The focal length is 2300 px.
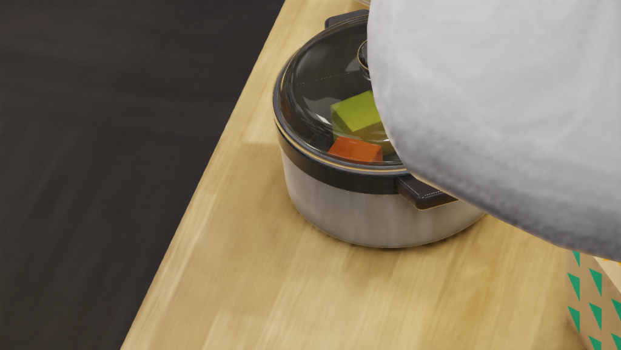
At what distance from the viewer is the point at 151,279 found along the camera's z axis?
2.27 m

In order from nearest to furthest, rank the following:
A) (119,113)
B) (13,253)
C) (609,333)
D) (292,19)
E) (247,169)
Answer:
(609,333)
(247,169)
(292,19)
(13,253)
(119,113)

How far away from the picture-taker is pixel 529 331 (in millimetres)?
1154

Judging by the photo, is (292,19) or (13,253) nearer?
(292,19)

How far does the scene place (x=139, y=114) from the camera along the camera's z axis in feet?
8.10

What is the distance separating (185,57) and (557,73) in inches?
78.50

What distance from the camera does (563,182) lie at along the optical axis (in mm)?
567

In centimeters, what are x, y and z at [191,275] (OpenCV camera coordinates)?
(-6.2, 5.3, 120.3)

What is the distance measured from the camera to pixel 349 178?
1172 mm

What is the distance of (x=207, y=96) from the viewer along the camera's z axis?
248.2 cm

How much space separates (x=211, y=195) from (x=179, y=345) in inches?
4.45

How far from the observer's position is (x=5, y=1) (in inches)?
103.87

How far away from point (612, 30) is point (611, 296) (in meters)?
0.55

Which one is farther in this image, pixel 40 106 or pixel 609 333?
pixel 40 106

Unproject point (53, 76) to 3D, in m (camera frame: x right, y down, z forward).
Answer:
(-0.283, -0.108, 2.529)

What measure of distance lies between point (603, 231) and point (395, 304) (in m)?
0.60

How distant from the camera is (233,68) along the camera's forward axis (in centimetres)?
251.4

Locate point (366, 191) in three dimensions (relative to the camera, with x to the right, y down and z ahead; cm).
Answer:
(2.9, 0.9, 117.5)

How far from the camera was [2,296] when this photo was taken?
89.51 inches

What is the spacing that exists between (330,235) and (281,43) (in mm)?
169

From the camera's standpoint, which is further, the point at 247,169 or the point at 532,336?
the point at 247,169

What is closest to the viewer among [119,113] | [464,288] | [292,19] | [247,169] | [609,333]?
[609,333]

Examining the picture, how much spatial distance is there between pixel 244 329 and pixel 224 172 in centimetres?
12.2
